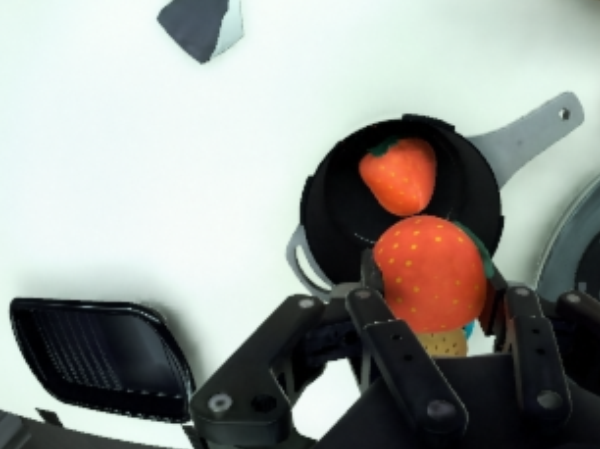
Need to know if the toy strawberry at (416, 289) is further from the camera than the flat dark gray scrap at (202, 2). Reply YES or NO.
NO.
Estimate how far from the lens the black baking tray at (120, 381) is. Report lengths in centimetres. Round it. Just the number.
41
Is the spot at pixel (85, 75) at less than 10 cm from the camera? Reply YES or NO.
NO.
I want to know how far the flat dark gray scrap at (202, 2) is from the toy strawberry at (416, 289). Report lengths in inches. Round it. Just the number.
10
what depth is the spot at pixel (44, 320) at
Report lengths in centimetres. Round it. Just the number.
40
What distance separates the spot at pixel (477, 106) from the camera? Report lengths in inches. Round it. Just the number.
10
